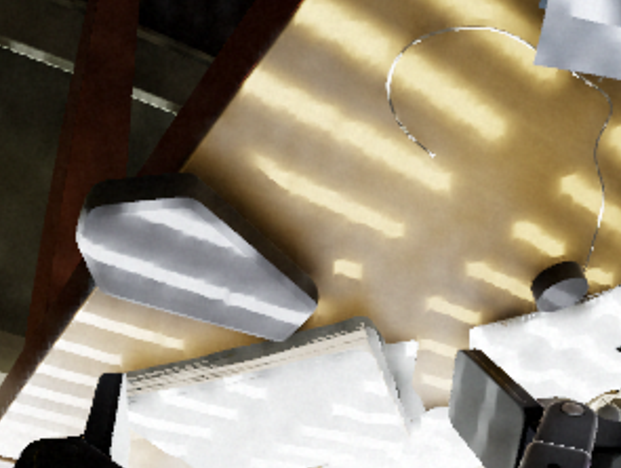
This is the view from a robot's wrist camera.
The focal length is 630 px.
closest to lens, the spot at pixel (x=190, y=458) or the small black cylinder at (x=550, y=296):
The small black cylinder at (x=550, y=296).
direct distance the white rectangular slab at (x=331, y=369)–the small black cylinder at (x=550, y=296):
12.2 centimeters.
closest to lens, the white rectangular slab at (x=331, y=369) or the grey block at (x=228, y=266):
The grey block.
true distance the spot at pixel (x=483, y=403) to the grey block at (x=228, y=266):
13.2 centimeters.
viewer distance to the spot at pixel (x=483, y=403):
14.7 centimeters.
distance the spot at pixel (x=411, y=332) to the spot at pixel (x=196, y=32):
79.0 centimeters.
deeper of the spot at pixel (x=243, y=135) and the spot at pixel (x=196, y=32):
The spot at pixel (x=196, y=32).
